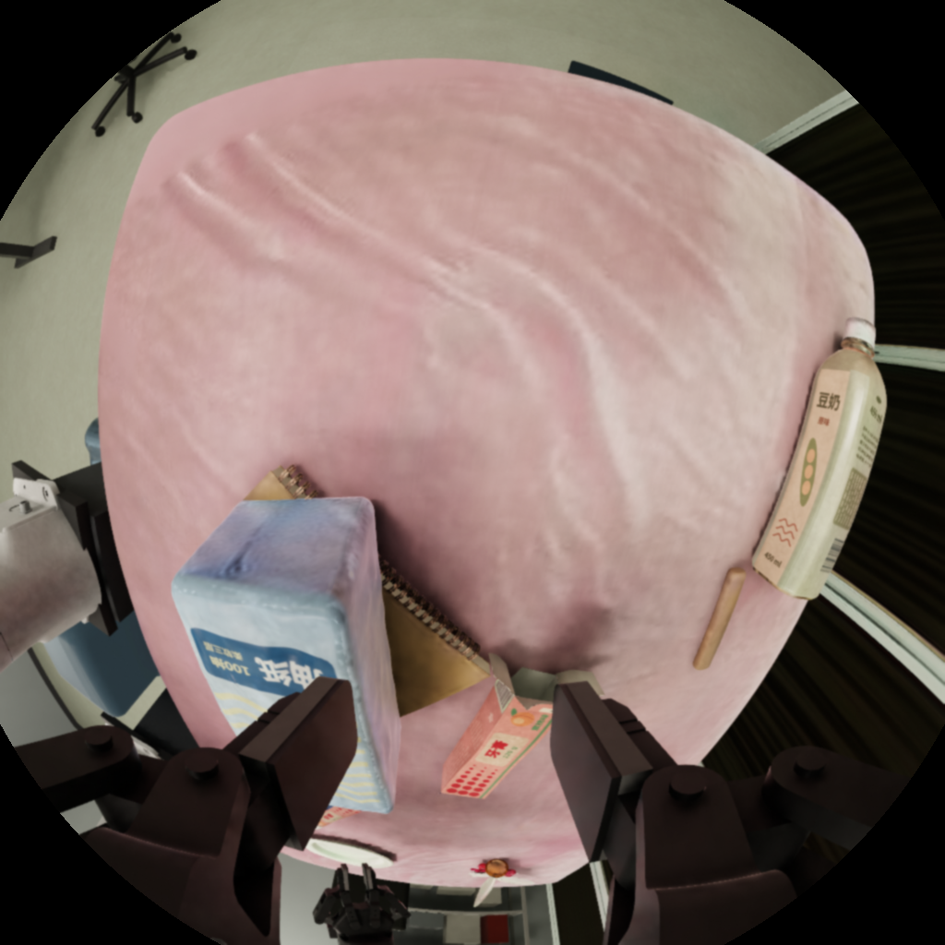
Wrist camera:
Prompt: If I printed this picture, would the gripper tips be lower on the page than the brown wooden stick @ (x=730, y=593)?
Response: yes

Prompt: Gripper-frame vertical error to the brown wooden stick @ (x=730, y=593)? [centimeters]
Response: down 2.2 cm

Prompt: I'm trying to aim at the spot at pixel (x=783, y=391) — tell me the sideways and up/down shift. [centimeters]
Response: right 23.7 cm, up 13.1 cm

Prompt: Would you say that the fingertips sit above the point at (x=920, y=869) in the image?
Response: yes

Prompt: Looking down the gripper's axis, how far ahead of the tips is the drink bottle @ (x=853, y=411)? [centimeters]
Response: about 7.5 cm

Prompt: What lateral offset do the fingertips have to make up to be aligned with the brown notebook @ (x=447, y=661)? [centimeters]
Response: left 1.3 cm

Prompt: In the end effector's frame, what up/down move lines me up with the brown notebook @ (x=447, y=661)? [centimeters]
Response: down 5.9 cm

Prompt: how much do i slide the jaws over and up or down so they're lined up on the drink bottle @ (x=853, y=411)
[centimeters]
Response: right 26.5 cm, up 10.7 cm

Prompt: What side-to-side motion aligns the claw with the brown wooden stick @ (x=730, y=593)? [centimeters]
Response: right 20.9 cm

